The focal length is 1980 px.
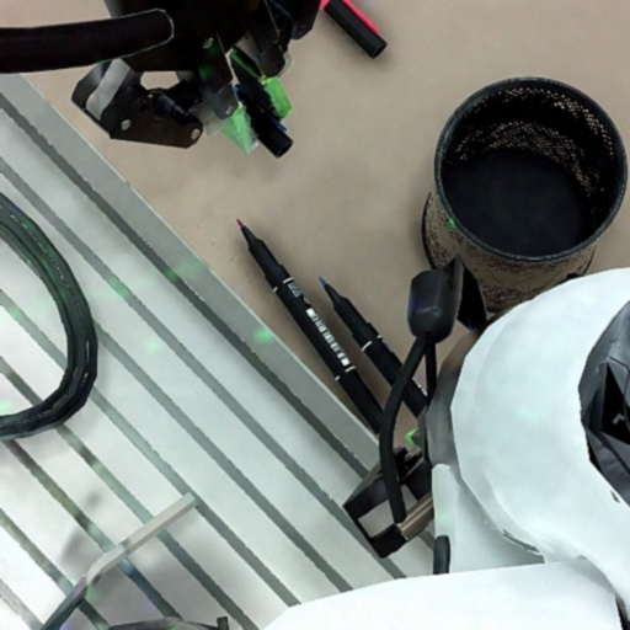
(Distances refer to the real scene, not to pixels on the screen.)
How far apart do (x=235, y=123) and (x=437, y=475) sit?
243mm

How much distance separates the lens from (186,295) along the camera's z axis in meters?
1.08

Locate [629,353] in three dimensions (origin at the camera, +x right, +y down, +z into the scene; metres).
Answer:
(0.085, 0.010, 0.533)

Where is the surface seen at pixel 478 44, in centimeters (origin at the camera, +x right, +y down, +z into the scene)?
(7.9, -13.1, 96.0)

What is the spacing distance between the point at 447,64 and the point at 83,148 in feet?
0.78

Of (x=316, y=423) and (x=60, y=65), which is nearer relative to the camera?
(x=60, y=65)

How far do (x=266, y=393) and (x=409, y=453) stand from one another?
0.23m

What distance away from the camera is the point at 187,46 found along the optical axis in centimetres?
79.5

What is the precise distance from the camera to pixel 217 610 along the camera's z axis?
1.04m

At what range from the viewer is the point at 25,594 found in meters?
1.04

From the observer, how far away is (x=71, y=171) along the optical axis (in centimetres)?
109.6

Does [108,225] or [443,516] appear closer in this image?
[443,516]

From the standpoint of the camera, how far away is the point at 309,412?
1.06 metres

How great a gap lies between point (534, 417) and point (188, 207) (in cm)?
41.8

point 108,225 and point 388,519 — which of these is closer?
point 388,519

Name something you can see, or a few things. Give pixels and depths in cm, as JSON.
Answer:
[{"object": "black mesh pen holder", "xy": [537, 198], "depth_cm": 93.9}]

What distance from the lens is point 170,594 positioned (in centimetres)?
104.0

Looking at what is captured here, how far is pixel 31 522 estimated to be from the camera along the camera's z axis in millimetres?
1048
